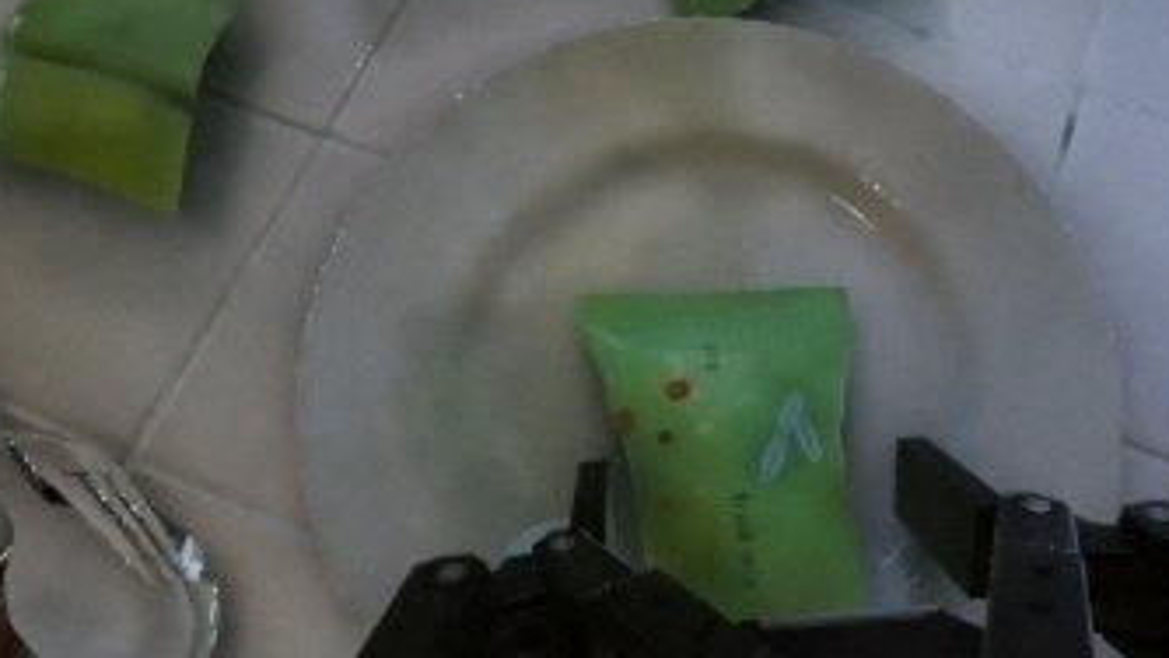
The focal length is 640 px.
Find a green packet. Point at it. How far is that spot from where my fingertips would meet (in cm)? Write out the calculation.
Where the fingertips would meet: pixel (750, 473), depth ≈ 17.0 cm
Green packet: pixel (124, 75), depth ≈ 18.5 cm
Ahead = object depth - fingertip depth = 18.5 - 17.0 = 1.5 cm
Right of the fingertips ≈ -17.7 cm
Down from the fingertips ≈ -11.2 cm
Straight-line distance = √(ahead² + right² + down²) = √(1.5² + (-17.7)² + (-11.2)²) = 21.0 cm
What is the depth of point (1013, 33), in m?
0.222
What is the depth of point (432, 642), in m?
0.091
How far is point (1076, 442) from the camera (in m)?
0.166
